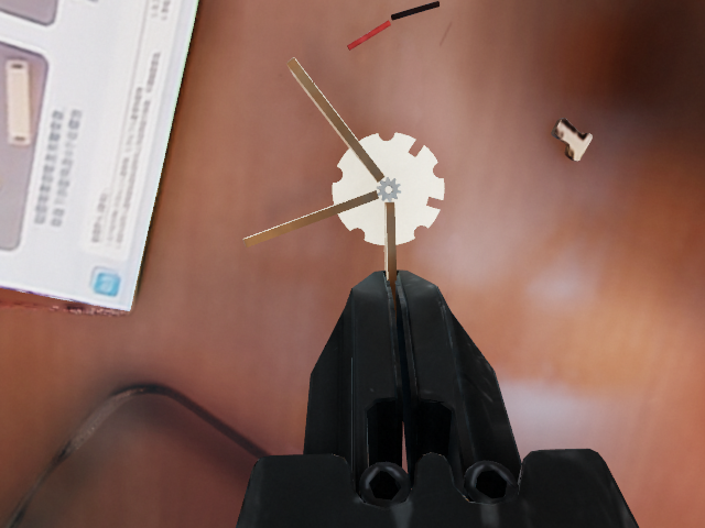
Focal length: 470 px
Q: For this image, determine the depth of the partly assembled paddle wheel at (371, 205).
A. 89.4 centimeters B. 23.4 centimeters C. 12.0 centimeters D. 45.8 centimeters
A: C
Q: Depth of the small scrap at (567, 136) from the viewer?
A. 24.0 centimeters B. 13.7 centimeters
A: B
Q: Depth order question: does the spot at pixel (416, 326) come after the spot at pixel (122, 235) going away from the camera?
A. Yes B. No
A: B
Q: What distance is the spot at pixel (379, 374) from the camera at?
A. 7.7 centimeters B. 23.4 centimeters C. 13.4 centimeters
A: A
Q: how far apart the partly assembled paddle wheel at (371, 205) and the small scrap at (567, 136)
A. 11.8 centimeters B. 21.9 centimeters C. 40.4 centimeters D. 6.4 centimeters
A: D
